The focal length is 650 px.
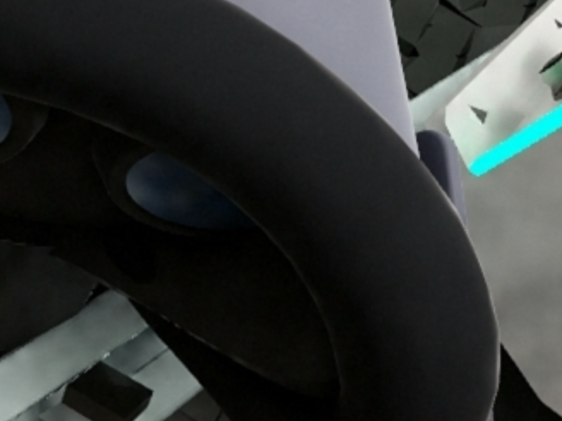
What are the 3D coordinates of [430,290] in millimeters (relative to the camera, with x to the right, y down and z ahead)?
(21, 12, 100)

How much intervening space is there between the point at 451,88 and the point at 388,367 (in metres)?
0.209

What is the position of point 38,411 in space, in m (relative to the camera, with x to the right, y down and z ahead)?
(-0.068, 0.057, 0.171)

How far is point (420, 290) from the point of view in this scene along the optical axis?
3.93 inches

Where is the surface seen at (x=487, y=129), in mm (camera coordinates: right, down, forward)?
(75, -30, 263)

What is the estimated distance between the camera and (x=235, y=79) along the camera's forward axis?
0.093 m

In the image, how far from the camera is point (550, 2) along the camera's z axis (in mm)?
319

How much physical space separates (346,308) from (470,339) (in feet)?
0.061

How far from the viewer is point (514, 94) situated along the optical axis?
0.914 ft

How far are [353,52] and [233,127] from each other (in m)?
0.032

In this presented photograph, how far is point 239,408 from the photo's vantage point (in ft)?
0.479

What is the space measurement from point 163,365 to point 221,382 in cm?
3.9

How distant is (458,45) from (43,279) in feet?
0.945

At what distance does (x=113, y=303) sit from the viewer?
0.182 m

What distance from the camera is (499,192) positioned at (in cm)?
23.7

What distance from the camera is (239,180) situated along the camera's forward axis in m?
0.100

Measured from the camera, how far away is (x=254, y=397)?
0.473ft
